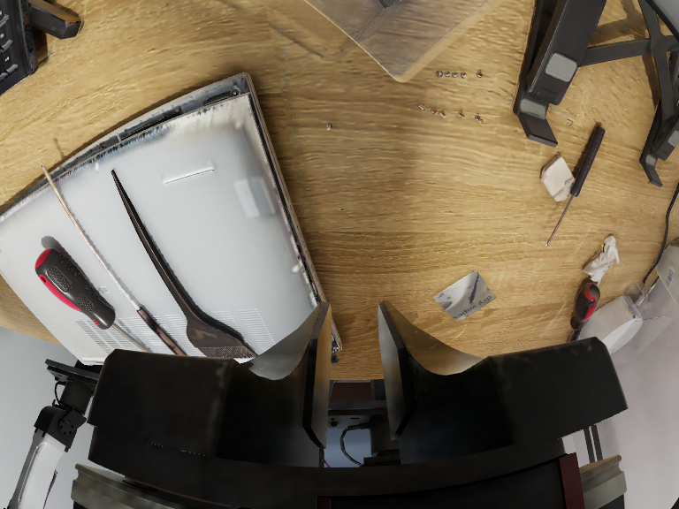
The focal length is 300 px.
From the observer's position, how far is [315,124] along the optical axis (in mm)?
163

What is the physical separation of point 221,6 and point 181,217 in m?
0.127

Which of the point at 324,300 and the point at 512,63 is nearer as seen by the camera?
the point at 512,63

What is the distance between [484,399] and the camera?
3.2 centimetres

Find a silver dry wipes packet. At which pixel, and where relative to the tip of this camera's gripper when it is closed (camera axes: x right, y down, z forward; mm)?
[474,294], offset (116, 15, 114)

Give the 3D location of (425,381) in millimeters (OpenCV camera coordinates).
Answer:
(19, 28, 62)

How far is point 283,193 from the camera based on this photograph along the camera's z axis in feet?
0.581

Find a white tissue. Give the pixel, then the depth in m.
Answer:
(601, 258), 0.222 m

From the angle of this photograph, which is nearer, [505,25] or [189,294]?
[505,25]

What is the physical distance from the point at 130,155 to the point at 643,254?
498 millimetres

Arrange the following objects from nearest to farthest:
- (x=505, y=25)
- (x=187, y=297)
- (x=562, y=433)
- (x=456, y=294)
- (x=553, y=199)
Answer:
(x=562, y=433), (x=505, y=25), (x=553, y=199), (x=187, y=297), (x=456, y=294)

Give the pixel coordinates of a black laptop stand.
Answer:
(572, 19)

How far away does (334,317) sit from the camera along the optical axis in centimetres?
27.3

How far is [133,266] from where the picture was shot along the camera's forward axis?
0.197 m

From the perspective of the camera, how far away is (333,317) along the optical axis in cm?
27.3

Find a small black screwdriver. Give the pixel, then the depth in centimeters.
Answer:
[587, 164], 16.1 centimeters

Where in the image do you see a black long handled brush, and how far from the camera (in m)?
(214, 340), 0.245 m

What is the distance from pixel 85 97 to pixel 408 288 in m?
0.291

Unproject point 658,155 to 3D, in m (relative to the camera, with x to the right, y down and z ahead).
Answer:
(0.262, -0.082, 0.140)

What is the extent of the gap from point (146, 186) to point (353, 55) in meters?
0.141

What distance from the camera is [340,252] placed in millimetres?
224

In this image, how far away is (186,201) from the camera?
0.163 m
